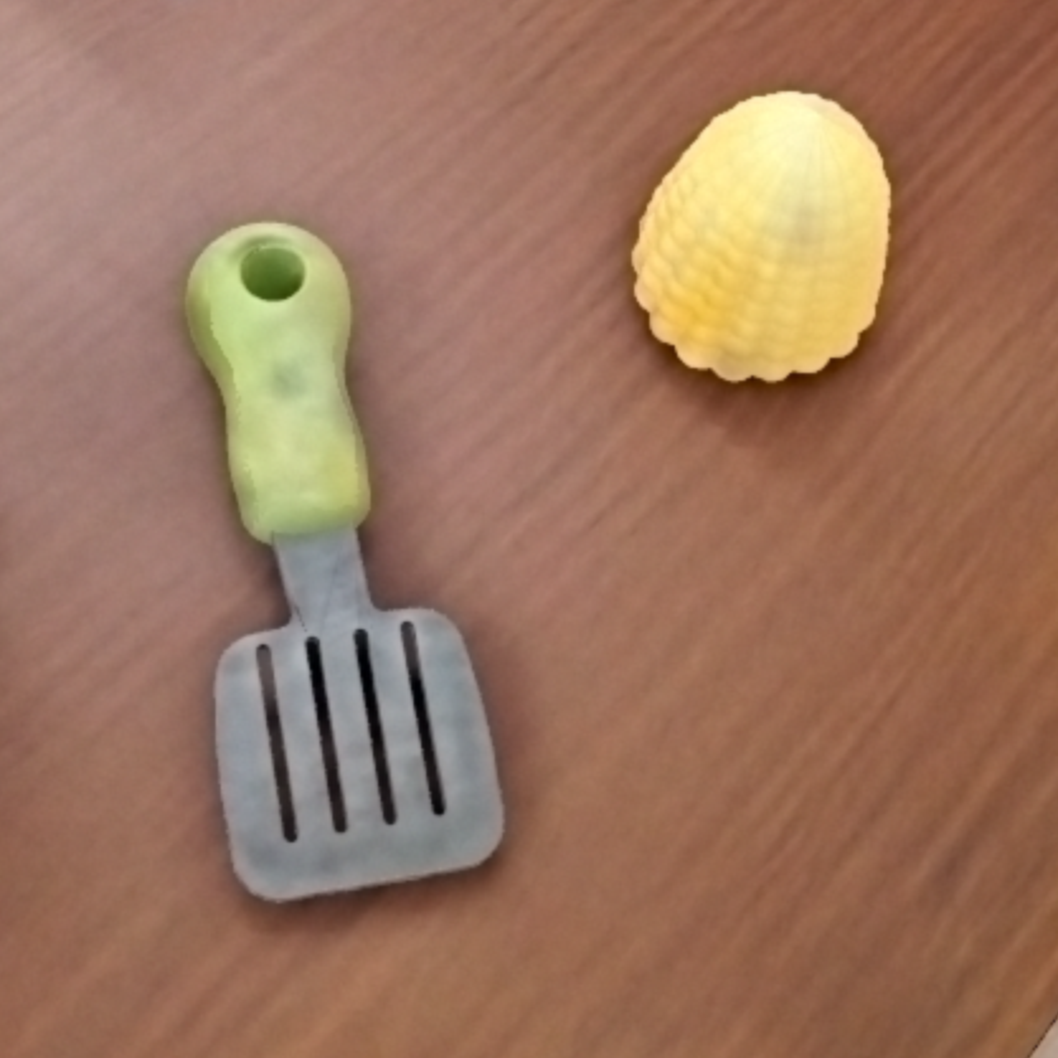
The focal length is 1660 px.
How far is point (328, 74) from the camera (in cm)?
26.9
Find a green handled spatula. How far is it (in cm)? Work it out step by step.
Position in the image: (287, 323)
Opposite edges: (261, 223), (376, 885)
Apparent size = sqrt((376 - 261)^2 + (885 - 223)^2) = 672 px
True size: about 8.9 cm
Depth = focal length * true size / apparent size = 1660 * 8.9 / 672 = 22.0 cm
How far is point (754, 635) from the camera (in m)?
0.23
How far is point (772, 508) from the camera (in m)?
0.24
